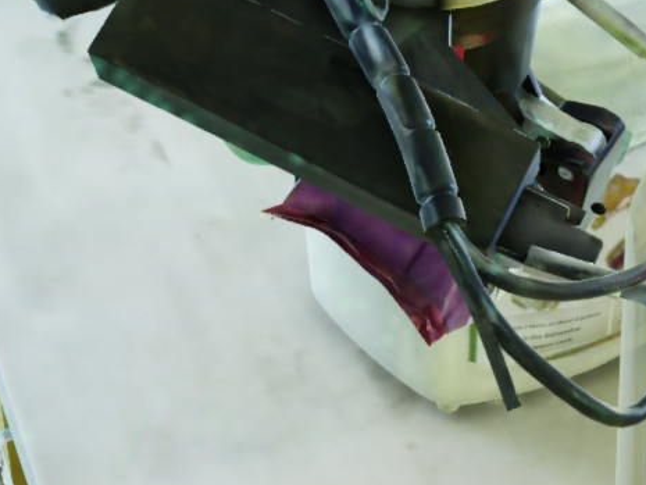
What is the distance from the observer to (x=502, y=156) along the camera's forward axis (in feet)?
2.248

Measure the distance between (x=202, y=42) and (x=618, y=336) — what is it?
0.447 meters

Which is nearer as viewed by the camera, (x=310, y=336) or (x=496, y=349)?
(x=496, y=349)

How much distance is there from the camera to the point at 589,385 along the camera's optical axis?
1112mm

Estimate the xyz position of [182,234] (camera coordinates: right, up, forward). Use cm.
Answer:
(-7.0, 0.4, 123.6)

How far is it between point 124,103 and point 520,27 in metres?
0.619

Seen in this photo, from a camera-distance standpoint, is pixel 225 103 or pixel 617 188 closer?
pixel 225 103

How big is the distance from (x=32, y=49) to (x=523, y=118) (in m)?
0.667

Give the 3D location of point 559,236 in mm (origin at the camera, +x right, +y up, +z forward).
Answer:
(66, 2, 686)

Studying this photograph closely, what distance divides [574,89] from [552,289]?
0.361 meters

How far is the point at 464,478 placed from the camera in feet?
3.475

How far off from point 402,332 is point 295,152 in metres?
0.399

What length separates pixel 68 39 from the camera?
1.419 metres

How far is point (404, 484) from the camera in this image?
105.8 centimetres

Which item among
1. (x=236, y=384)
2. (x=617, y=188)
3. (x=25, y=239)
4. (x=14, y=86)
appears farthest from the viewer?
(x=14, y=86)

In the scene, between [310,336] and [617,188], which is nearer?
[617,188]

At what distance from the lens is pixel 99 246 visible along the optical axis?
1230 millimetres

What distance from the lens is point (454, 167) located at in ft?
2.250

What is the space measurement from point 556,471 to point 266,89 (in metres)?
0.402

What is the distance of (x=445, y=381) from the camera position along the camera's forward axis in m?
1.084

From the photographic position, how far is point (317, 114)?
2.289 feet

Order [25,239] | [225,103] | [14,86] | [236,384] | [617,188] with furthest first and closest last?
1. [14,86]
2. [25,239]
3. [236,384]
4. [617,188]
5. [225,103]

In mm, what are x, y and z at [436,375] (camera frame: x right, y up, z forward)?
(50, -59, 1084)
